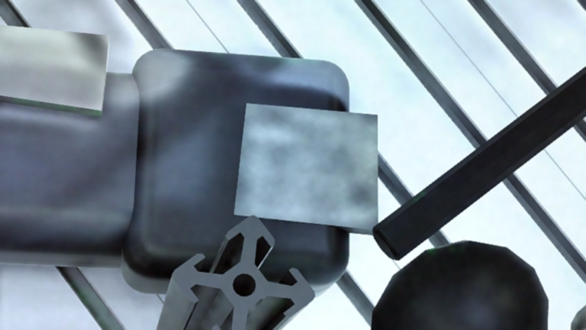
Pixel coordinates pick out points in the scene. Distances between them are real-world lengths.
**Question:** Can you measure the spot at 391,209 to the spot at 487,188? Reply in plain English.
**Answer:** Best guess: 117 mm.

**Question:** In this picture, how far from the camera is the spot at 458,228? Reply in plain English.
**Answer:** Roughly 335 mm from the viewpoint.

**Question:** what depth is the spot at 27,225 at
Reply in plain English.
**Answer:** Looks like 280 mm.

